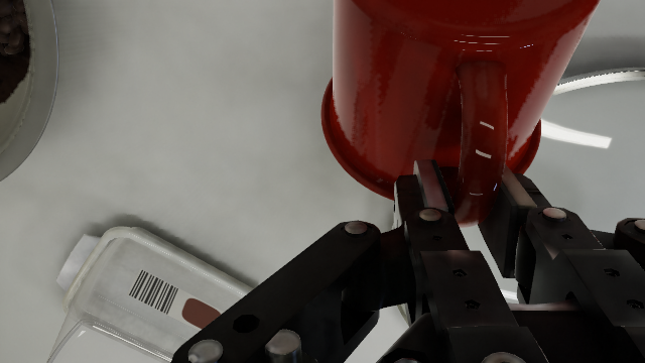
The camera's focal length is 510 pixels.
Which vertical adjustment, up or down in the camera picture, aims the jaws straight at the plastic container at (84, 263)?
Down
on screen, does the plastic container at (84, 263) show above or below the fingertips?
Below
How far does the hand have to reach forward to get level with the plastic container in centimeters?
11.8cm
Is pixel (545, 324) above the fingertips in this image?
No
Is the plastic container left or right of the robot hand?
Left
